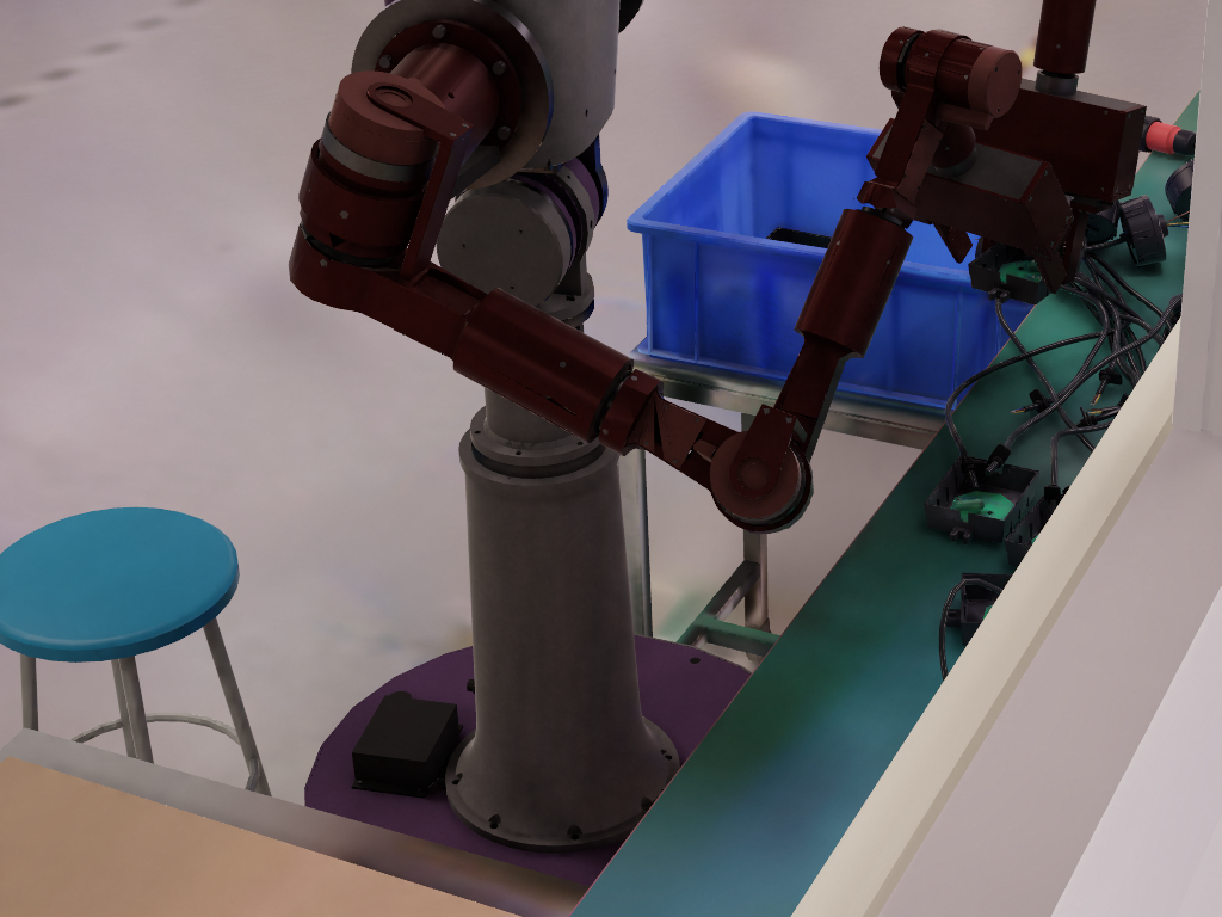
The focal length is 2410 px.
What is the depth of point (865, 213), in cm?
187.9
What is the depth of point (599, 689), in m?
2.46
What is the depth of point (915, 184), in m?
1.91
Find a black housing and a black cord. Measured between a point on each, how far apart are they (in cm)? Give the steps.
Black housing: at (946, 504), depth ≈ 210.2 cm
Black cord: at (974, 466), depth ≈ 211.1 cm
Gap across the image ≈ 4.2 cm
Depth gap = 211.1 - 210.2 = 0.9 cm
Straight-line distance = √(gap across the image² + depth gap²) = √(4.2² + 0.9²) = 4.3 cm
